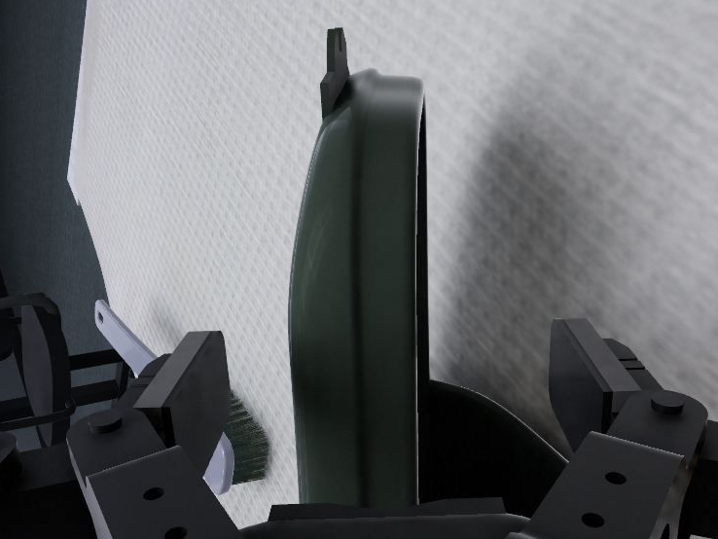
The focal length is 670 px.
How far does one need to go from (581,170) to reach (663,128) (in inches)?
1.16

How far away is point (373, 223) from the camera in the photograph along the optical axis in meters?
0.144

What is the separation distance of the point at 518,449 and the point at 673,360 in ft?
0.218

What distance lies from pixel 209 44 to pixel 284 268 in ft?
0.522

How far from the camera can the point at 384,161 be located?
0.147 m

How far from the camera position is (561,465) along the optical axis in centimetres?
21.5

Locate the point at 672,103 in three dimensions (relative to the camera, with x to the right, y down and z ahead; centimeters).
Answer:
(8.7, -4.6, 18.1)

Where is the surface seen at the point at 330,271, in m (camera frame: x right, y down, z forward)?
(-0.006, 0.001, 0.144)

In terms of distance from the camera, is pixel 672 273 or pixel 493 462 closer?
pixel 672 273

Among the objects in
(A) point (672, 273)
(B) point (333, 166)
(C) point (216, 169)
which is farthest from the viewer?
(C) point (216, 169)

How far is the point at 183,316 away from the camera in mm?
500

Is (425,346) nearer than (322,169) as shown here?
No

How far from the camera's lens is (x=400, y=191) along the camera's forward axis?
14.5cm

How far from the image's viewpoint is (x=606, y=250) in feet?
0.667

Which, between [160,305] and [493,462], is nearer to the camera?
[493,462]

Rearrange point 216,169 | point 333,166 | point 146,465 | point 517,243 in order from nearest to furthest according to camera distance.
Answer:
point 146,465 → point 333,166 → point 517,243 → point 216,169

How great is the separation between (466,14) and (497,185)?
0.064 meters

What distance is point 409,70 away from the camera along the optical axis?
0.271 metres

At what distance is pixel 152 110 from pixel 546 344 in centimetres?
39.2

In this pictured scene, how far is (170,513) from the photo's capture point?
79 millimetres

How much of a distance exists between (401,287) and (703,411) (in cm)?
6.4

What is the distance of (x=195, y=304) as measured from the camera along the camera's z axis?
48.0 cm

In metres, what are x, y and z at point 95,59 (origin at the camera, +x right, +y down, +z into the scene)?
(-0.239, -0.191, 0.617)
